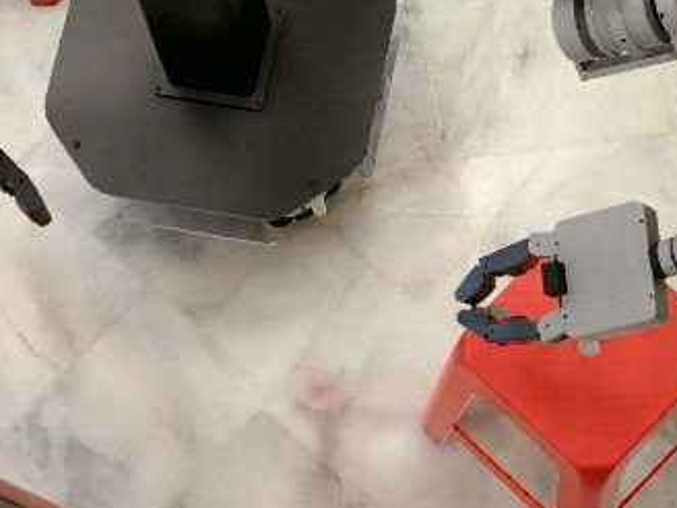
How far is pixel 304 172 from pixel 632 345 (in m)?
0.599

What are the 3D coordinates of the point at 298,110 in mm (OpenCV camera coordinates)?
(-63, -223, 2774)

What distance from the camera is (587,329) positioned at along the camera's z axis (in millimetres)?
2216

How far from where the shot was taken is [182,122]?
2.780 meters

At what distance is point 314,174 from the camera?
107.83 inches

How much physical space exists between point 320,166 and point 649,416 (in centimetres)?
65.9

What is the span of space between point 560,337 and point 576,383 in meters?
0.185

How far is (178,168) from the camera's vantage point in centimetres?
275.7

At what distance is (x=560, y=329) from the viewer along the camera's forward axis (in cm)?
224.1

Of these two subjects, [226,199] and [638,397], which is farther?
[226,199]

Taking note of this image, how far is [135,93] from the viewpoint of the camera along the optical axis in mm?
2801

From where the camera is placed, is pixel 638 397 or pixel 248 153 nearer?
pixel 638 397

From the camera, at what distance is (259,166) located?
274.9 cm

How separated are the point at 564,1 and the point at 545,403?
638 millimetres

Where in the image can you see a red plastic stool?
(620,395)

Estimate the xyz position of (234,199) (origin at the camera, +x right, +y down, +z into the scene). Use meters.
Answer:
(-0.160, -0.084, 2.735)

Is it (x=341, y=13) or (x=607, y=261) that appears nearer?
(x=607, y=261)

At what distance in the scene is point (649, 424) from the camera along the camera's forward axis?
2404 millimetres
